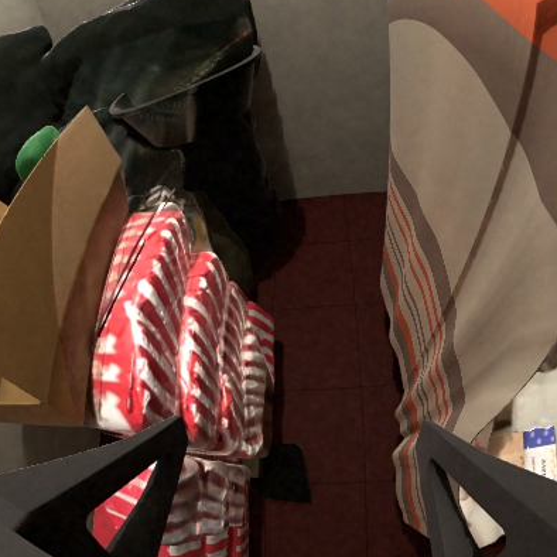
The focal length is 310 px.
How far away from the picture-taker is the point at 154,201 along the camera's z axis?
72.4 centimetres

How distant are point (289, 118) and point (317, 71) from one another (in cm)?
22.4

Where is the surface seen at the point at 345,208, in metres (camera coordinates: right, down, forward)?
(0.298, -0.318, 1.341)

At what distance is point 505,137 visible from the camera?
0.15 meters

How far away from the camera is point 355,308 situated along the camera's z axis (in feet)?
3.45

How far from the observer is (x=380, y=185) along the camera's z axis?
4.371ft

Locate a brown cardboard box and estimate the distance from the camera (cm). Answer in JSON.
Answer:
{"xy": [14, 342], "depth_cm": 23.8}

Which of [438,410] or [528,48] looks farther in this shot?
[438,410]

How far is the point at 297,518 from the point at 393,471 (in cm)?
31.7

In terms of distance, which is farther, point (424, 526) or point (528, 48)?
point (424, 526)

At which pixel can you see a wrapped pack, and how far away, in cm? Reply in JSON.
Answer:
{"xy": [256, 388], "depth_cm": 72.4}

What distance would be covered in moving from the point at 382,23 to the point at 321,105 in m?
0.40

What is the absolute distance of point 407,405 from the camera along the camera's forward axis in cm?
49.4

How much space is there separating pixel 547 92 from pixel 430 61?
20.4 centimetres

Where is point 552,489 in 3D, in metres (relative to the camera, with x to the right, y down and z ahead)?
(0.056, 0.044, 0.034)

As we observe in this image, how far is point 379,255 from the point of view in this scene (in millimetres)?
1158

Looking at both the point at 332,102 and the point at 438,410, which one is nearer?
the point at 438,410

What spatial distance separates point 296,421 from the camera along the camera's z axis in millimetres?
878

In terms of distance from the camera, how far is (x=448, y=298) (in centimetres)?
30.9
